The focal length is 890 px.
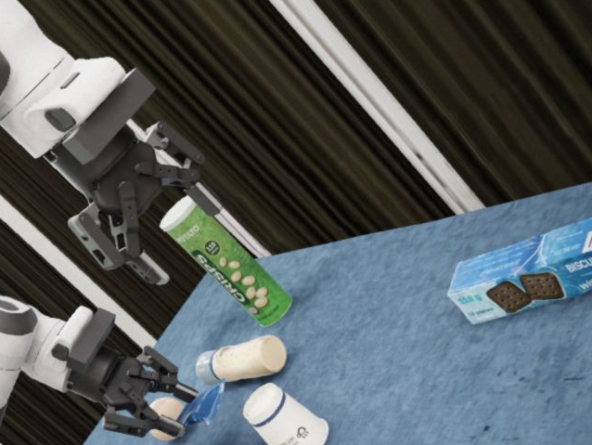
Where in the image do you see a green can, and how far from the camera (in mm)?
(233,277), 1368 mm

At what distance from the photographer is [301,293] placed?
1.423 metres

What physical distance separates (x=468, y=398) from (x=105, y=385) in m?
0.494

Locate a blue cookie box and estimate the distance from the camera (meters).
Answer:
(483, 296), 1.005 meters

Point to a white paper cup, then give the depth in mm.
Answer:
(306, 438), 1058 mm

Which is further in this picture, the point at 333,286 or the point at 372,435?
the point at 333,286

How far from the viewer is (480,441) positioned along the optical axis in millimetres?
889

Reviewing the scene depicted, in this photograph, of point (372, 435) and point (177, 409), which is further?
point (177, 409)

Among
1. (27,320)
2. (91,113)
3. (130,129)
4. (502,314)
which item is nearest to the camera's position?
(91,113)

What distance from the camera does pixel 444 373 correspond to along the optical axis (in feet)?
3.312

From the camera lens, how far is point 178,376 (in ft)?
4.958

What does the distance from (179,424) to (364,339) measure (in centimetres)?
27.0

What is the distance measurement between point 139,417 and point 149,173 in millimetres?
484

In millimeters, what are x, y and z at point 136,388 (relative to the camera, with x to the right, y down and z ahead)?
(-215, 225, 1191)

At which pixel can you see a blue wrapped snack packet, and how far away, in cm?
(207,402), 115.7 cm

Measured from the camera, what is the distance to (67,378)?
3.860 feet

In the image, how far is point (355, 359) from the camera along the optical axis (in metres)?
1.160

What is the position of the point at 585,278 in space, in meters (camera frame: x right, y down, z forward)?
(0.296, 0.057, 0.936)

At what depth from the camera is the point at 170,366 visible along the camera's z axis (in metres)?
1.229

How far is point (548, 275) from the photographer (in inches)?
37.38

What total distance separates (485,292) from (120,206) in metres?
0.428
